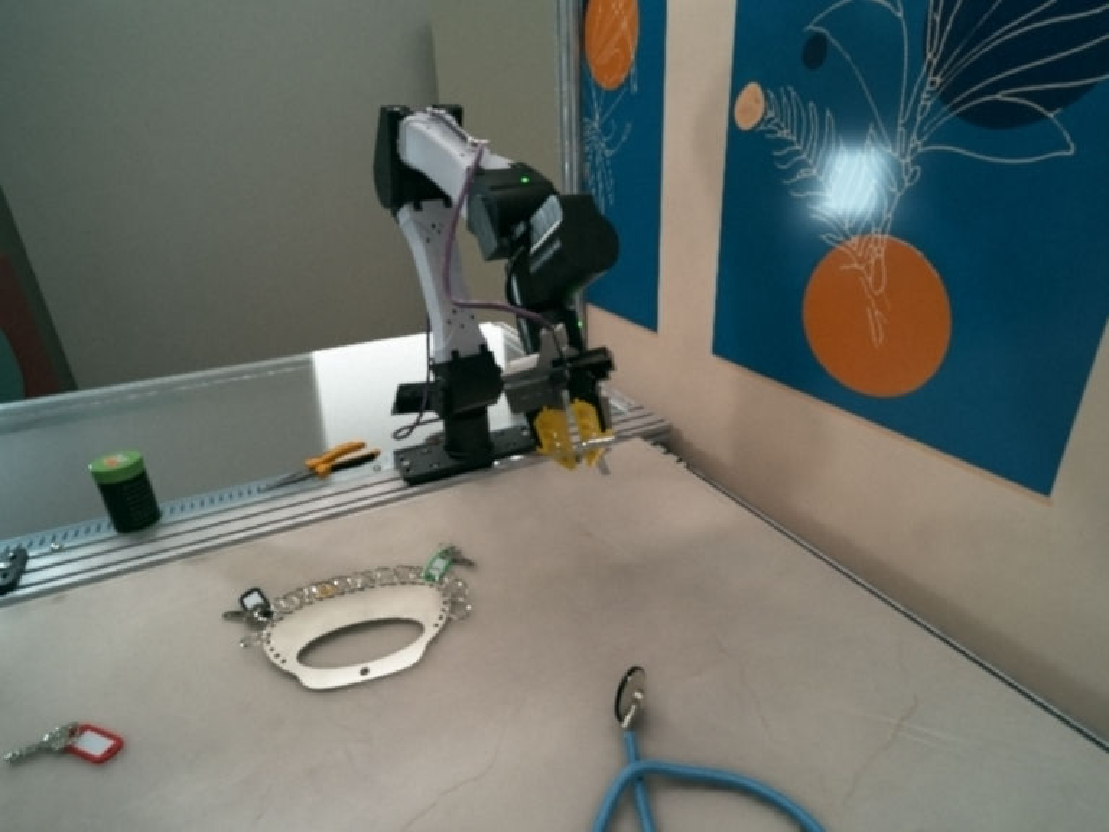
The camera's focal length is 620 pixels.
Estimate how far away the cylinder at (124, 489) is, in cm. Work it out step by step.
Real size ≈ 9.5 cm
Edge pixels: (112, 453), (138, 531)
Size in the image = sqrt((138 - 112)^2 + (531 - 453)^2) = 82 px
Distance = focal length * real size / size in the image = 620 * 9.5 / 82 = 71.8 cm
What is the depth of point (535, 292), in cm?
56.0
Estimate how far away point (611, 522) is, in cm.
72.4
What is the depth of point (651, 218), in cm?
89.7
